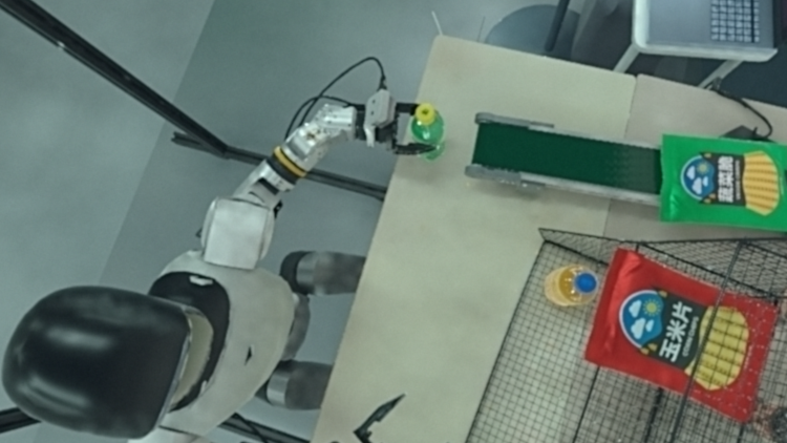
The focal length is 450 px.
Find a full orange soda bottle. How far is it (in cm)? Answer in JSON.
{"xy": [565, 291], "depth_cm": 67.1}
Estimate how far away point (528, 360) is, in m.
0.78
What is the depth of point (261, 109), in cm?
177.2
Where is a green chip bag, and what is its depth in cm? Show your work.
Location: (722, 172)
Endpoints: (663, 177), (786, 186)
Apparent span = √((786 - 663)² + (186 - 177)²) = 123 px
Real span ≈ 19.9 cm
Depth = focal length × real span / apparent span = 450 × 19.9 / 123 = 72.8 cm
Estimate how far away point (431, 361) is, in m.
0.79
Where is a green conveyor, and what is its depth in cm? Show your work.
Location: (505, 149)
Endpoints: (561, 188), (572, 131)
Apparent span = √((572 - 561)² + (188 - 131)²) = 58 px
Real span ≈ 10.4 cm
Depth = focal length × real span / apparent span = 450 × 10.4 / 58 = 80.7 cm
